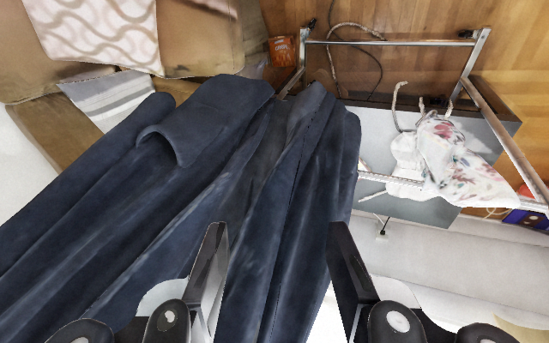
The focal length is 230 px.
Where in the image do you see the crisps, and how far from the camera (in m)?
[282, 55], 1.250 m

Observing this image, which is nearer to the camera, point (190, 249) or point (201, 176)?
point (190, 249)

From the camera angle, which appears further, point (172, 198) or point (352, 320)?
point (172, 198)

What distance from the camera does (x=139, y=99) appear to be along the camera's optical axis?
1.092 metres

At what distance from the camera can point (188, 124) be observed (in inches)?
19.18

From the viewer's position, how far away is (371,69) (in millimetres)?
1183

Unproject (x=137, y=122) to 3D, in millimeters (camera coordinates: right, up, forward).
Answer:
(-278, 100, 473)

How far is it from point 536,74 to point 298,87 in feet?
3.420

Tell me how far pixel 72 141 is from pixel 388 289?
143.9 centimetres

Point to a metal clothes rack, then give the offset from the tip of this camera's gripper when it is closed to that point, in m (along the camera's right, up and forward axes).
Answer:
(533,185), offset (0.557, -0.001, 0.395)

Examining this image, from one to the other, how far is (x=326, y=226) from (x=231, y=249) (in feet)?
0.605

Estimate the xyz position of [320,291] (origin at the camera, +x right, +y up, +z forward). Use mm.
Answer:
(77, -201, 390)

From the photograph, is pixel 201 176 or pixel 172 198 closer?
pixel 172 198

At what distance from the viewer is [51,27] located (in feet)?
2.730

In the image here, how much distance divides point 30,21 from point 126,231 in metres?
1.071

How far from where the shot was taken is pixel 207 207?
1.349 ft

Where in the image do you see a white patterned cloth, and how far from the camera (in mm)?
[449,174], 500 mm

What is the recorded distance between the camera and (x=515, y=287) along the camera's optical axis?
1170 mm

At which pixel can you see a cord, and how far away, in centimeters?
[395,120], 84.3 centimeters

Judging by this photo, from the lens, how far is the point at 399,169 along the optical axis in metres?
0.940

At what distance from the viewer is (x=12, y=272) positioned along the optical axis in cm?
29.0
